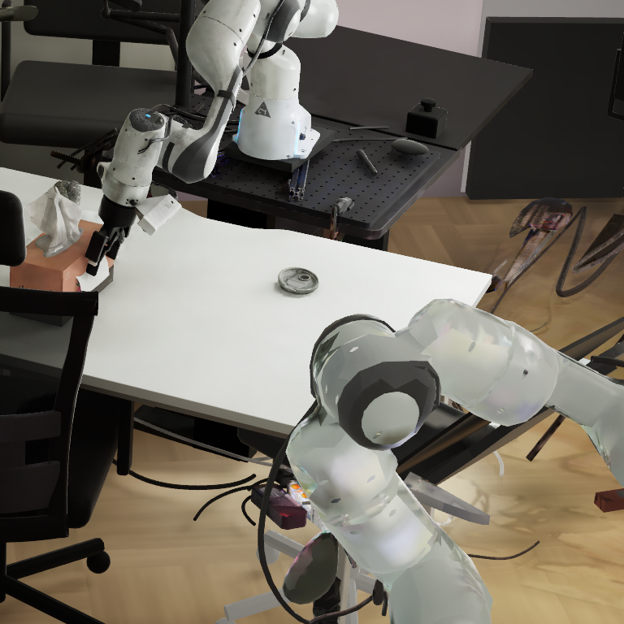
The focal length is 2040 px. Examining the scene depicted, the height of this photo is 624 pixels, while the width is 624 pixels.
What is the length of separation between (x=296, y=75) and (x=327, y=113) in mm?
497

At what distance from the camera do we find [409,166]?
4790mm

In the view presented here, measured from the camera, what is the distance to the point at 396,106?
202.61 inches

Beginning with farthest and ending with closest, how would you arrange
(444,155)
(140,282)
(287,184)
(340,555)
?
(444,155), (287,184), (140,282), (340,555)

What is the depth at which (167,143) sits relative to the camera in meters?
3.968

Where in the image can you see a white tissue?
(69, 218)

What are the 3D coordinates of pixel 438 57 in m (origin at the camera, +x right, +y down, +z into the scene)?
(0.341, -0.688, 5.498)

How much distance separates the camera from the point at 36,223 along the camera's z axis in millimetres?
4037

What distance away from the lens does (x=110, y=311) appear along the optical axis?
4.065 m

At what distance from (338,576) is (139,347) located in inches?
22.99

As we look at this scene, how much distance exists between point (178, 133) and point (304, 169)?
702mm

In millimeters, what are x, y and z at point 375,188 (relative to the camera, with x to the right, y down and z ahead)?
(146, -281, 4655)

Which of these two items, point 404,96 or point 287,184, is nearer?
point 287,184

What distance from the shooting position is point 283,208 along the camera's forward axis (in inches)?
178.80

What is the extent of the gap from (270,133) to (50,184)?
0.508 m

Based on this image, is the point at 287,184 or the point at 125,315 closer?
the point at 125,315

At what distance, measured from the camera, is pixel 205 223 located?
4.473m

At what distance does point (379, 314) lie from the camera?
414.6 centimetres
